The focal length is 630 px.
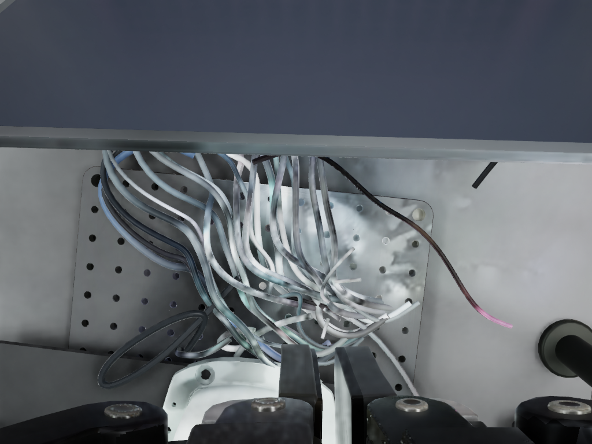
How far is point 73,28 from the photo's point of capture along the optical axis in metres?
0.31

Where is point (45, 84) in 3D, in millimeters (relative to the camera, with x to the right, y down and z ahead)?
(-105, -58, 264)

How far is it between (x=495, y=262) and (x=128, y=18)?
14.87 inches

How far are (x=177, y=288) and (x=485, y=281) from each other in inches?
10.71

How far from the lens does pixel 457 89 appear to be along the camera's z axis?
26.2 centimetres

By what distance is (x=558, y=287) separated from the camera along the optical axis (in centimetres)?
55.6

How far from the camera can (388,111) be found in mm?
246

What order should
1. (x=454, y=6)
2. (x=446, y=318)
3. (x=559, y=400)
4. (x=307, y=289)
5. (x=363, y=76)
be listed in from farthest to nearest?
(x=446, y=318)
(x=307, y=289)
(x=454, y=6)
(x=363, y=76)
(x=559, y=400)

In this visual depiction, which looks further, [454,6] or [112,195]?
[112,195]

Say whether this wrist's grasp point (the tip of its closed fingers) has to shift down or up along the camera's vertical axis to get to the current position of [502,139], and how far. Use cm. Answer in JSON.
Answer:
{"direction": "up", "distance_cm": 6.6}

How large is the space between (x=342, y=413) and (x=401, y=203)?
441 millimetres

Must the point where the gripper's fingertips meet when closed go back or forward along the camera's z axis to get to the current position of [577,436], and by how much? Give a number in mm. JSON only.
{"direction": "back", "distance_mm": 57}

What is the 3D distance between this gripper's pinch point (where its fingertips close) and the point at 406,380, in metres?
0.44

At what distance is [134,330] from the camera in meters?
0.56

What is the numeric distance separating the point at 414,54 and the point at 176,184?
0.997ft

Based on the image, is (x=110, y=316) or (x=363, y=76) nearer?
(x=363, y=76)

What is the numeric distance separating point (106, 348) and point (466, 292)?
12.36 inches

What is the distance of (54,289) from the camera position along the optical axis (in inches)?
22.54

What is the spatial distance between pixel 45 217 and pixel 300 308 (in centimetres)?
24.6

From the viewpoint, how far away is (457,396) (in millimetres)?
565

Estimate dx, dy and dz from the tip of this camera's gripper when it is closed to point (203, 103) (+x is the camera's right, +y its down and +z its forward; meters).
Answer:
(-0.043, -0.083, 0.121)

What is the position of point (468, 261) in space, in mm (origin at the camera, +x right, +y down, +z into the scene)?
(153, 35, 558)

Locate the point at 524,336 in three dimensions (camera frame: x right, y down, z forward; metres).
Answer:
(0.203, 0.102, 0.560)

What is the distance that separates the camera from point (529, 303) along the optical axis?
0.56 metres

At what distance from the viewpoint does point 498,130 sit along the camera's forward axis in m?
0.23

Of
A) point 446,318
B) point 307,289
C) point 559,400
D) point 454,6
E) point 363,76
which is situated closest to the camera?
point 559,400

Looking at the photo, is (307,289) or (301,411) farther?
(307,289)
